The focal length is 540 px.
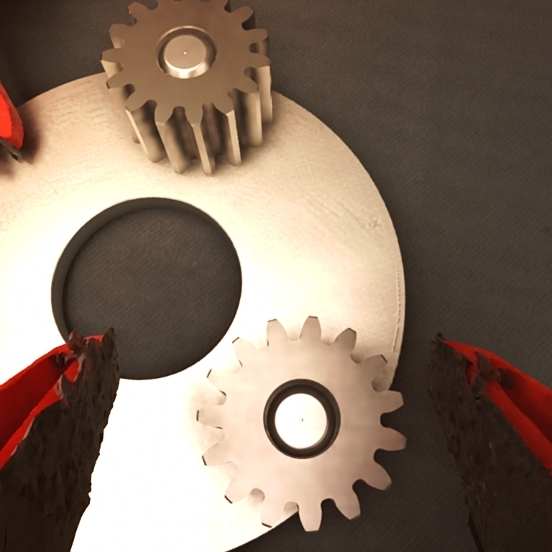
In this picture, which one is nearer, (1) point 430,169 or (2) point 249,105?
(2) point 249,105

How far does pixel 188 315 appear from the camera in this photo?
0.492ft

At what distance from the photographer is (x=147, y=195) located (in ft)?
0.499

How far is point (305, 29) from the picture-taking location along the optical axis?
0.178 metres

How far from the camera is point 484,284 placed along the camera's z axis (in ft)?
0.499

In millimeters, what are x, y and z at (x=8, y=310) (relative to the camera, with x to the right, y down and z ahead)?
(-70, 9, 143)

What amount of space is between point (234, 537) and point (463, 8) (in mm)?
174

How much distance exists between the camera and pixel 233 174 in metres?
0.154

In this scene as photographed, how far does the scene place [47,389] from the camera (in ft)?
0.269

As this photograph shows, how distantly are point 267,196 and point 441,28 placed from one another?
0.281 feet

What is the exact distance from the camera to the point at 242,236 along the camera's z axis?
148 millimetres

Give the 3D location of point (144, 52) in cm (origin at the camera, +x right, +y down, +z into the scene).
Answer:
(-3.3, -5.5, 13.5)

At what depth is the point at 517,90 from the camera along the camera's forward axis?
0.559 feet

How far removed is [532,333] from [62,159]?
0.459 ft

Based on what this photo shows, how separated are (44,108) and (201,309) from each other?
0.076 metres

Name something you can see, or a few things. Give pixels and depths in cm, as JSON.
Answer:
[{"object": "silver planetary gear", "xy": [352, 432], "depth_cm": 10.8}]

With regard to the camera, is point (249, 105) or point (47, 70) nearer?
point (249, 105)
